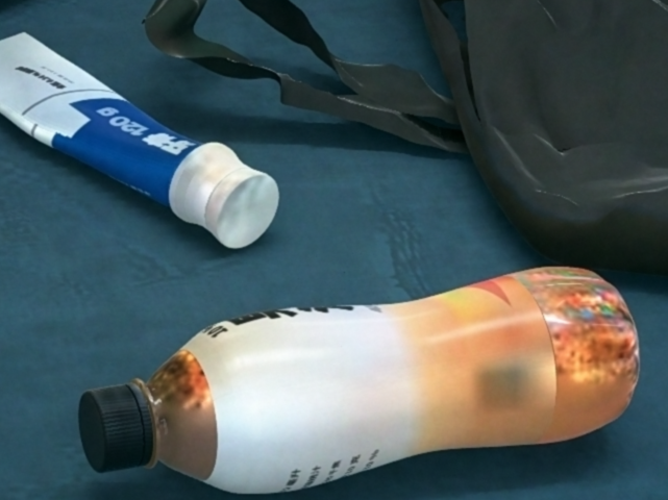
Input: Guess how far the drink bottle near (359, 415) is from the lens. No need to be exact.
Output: 97 cm
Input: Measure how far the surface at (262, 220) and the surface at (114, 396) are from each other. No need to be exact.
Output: 20 cm
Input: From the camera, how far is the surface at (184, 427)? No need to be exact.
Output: 95 cm
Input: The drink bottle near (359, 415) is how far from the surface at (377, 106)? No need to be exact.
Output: 29 cm
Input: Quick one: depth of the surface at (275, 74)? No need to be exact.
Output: 120 cm
